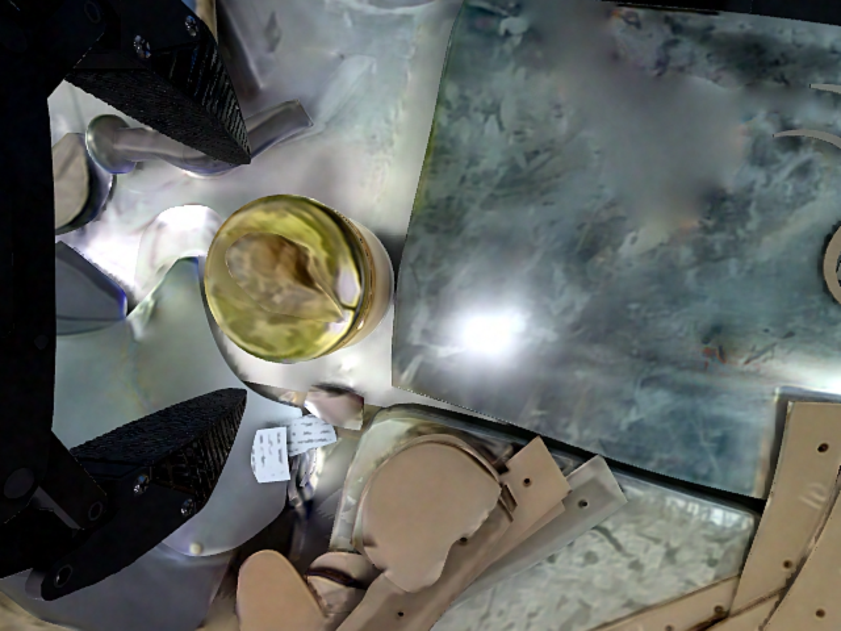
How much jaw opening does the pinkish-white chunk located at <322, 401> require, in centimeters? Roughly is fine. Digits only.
3

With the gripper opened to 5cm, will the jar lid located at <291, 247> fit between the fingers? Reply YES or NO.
NO

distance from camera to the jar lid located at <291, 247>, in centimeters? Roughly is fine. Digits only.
20

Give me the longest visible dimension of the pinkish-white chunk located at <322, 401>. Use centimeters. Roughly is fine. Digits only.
4

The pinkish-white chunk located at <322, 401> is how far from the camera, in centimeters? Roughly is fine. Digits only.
29

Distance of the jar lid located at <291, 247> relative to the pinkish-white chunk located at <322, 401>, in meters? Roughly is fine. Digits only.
0.12

